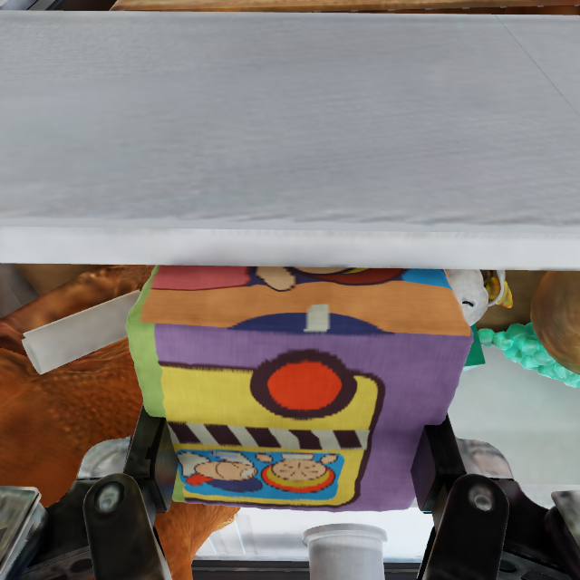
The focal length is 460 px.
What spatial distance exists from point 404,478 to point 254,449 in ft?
0.145

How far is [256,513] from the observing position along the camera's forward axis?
0.229m

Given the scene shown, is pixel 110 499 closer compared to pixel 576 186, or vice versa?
pixel 110 499

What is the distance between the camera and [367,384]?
10.7 cm

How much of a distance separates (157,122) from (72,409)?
0.107m

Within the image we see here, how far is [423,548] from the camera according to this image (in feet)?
0.919

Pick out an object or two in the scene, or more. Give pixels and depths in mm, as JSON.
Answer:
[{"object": "colourful activity cube", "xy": [369, 363], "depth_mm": 103}]

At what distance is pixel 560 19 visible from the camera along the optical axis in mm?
201

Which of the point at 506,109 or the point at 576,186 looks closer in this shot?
the point at 576,186

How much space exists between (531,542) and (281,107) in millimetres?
133

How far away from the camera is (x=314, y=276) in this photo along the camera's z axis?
0.371 feet

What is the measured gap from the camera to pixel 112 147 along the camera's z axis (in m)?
0.130

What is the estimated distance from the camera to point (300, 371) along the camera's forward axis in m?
0.105

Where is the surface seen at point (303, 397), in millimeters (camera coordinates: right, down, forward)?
(3, 26, 110)

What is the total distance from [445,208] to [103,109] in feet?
0.356

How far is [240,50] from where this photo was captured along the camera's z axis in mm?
176

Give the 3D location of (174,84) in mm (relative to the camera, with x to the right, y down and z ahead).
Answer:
(-39, -70, 156)
